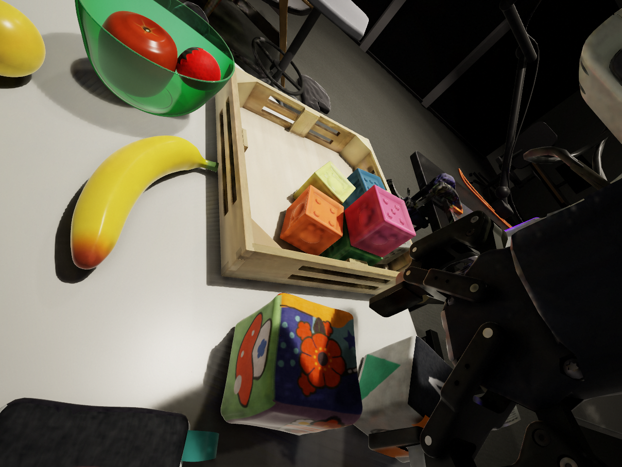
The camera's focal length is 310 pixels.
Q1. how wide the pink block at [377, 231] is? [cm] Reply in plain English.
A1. To fit around the pink block at [377, 231], the fingers should spread 8.2 cm.

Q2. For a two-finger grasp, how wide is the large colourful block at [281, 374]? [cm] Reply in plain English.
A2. The breadth of the large colourful block at [281, 374] is about 9.9 cm.

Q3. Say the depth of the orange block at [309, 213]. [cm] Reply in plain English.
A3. The orange block at [309, 213] appears at a camera distance of 33.4 cm.

